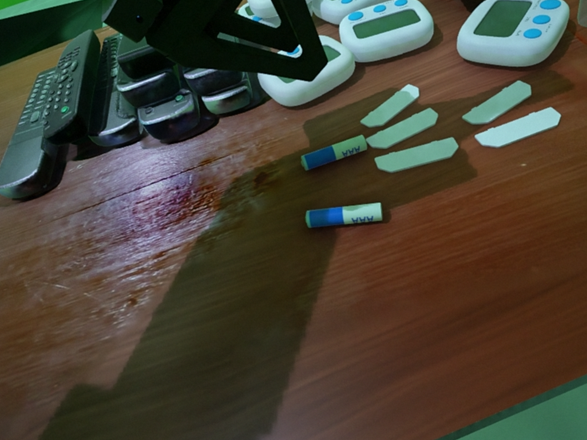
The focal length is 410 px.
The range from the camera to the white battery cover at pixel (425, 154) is 26 centimeters.
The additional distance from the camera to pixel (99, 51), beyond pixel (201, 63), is 26 centimeters.
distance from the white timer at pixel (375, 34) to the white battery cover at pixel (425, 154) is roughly 13 centimeters
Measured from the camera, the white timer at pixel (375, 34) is 33 centimeters away.
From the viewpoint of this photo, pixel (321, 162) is 27 centimeters away.
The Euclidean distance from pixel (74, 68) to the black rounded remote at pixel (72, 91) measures 4 centimeters.
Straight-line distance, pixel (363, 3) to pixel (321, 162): 19 centimeters.
